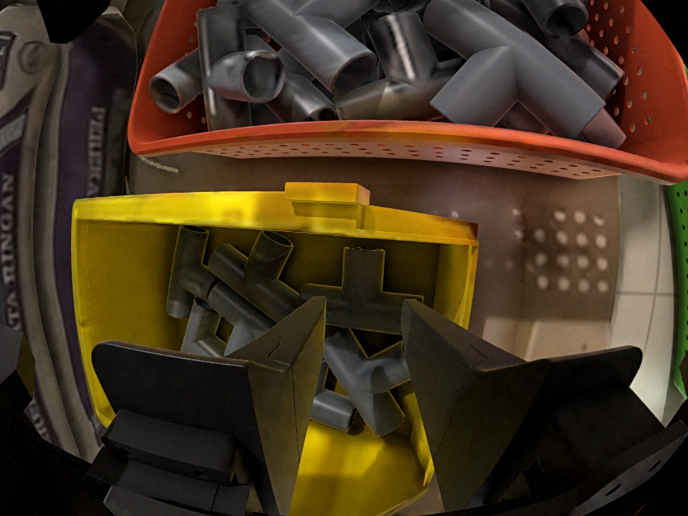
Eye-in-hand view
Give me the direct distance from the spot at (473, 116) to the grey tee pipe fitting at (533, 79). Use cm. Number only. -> 2.7
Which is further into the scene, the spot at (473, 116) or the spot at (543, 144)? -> spot at (473, 116)
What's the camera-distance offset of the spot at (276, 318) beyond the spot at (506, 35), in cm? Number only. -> 9.0
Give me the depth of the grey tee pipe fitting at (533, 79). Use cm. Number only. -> 8.1
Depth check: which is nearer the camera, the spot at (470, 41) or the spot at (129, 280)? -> spot at (470, 41)
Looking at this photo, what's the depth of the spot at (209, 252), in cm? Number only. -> 20.7
